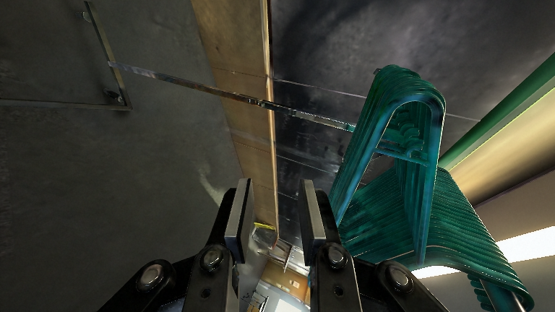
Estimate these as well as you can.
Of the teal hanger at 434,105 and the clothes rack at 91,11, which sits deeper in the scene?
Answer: The clothes rack.
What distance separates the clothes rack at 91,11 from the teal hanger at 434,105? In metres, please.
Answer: 1.324 m.
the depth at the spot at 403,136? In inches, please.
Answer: 8.1 in.
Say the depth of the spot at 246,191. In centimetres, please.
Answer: 8.9 cm.
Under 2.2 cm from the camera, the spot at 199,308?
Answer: Nope.
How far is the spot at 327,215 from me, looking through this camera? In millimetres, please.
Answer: 81 mm.
